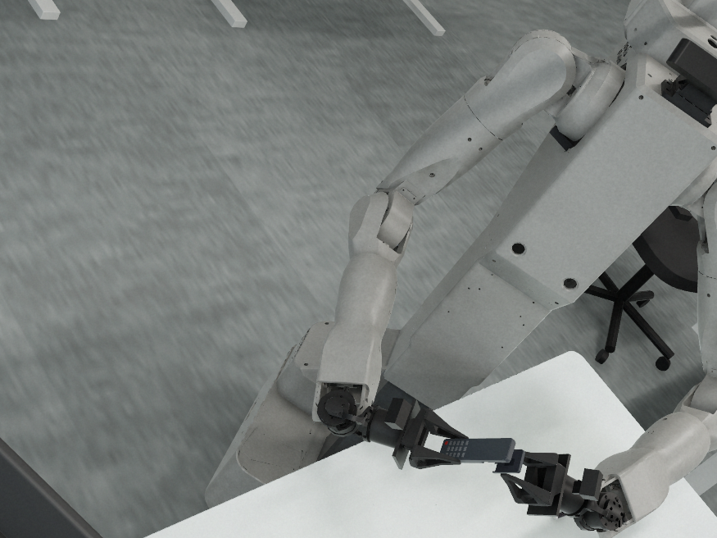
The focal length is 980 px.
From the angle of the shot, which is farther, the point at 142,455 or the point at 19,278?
the point at 19,278

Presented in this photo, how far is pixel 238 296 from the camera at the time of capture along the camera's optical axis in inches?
120.36

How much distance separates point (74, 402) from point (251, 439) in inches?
19.02

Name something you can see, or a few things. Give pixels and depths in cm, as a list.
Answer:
- dark grey remote control (465,451): 156.2 cm

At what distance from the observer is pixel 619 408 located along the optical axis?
2225mm

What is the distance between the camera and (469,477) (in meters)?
1.82

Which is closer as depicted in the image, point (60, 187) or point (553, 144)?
point (553, 144)

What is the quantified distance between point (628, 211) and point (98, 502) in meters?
1.41

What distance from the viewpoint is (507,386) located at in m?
2.07

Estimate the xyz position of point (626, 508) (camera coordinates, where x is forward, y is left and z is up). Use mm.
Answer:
(1721, -470, -420)

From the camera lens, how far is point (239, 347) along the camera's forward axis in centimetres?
291.3

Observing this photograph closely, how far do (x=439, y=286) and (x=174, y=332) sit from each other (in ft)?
3.24

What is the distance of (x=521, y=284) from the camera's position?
75.89 inches

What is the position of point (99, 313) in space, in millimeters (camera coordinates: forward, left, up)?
(2725, 722, -125)

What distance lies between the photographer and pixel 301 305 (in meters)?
3.18

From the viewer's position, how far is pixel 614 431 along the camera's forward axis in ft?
7.07

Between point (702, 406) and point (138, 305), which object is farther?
point (138, 305)

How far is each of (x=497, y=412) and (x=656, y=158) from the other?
62.0 cm
